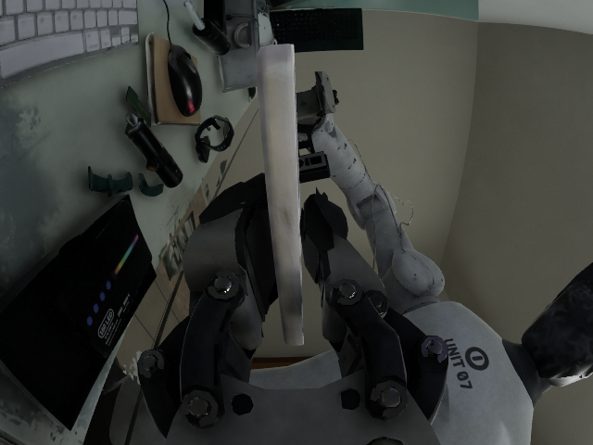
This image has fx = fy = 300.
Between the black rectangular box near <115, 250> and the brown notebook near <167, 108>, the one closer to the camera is the black rectangular box.
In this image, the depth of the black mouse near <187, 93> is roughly 0.34 meters.
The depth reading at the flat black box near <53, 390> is 0.13 meters.
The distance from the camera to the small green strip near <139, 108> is 0.27 meters.
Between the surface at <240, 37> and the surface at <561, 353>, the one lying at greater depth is the surface at <240, 37>.
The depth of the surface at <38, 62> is 0.13 meters.
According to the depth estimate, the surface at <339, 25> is 1.01 meters from the camera.
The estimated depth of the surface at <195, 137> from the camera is 0.45 meters.
